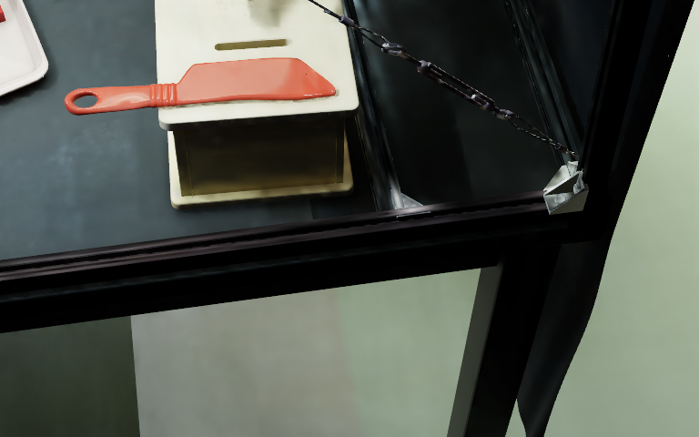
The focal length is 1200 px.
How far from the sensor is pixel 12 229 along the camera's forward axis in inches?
37.71

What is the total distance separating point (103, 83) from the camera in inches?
41.40

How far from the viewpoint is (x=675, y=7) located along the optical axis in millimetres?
801

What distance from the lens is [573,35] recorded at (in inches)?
39.61

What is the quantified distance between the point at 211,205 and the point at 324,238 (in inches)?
3.99

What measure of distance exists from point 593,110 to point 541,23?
0.24m

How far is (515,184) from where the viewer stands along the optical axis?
998mm

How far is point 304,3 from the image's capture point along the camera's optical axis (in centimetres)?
96.0

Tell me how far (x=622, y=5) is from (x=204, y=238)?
14.29 inches

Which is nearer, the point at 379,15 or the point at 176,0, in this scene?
the point at 176,0

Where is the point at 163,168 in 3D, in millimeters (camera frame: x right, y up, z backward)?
(-155, 41, -998)

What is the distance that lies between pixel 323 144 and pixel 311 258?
9.1cm

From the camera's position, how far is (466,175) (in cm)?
100.3

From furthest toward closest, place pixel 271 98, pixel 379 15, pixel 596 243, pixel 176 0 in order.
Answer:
pixel 379 15 > pixel 596 243 > pixel 176 0 > pixel 271 98

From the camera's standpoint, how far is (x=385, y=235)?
95.7cm

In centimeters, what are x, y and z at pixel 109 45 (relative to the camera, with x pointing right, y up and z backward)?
(-21.6, 15.6, -107.9)

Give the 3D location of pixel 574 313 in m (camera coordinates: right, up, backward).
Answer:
(0.218, -0.092, -1.157)

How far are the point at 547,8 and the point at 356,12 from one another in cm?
17.5

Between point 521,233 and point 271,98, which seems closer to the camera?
point 271,98

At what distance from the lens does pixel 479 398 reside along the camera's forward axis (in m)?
1.24

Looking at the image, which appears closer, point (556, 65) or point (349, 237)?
point (349, 237)

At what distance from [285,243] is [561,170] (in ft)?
0.78

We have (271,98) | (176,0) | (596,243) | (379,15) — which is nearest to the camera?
(271,98)
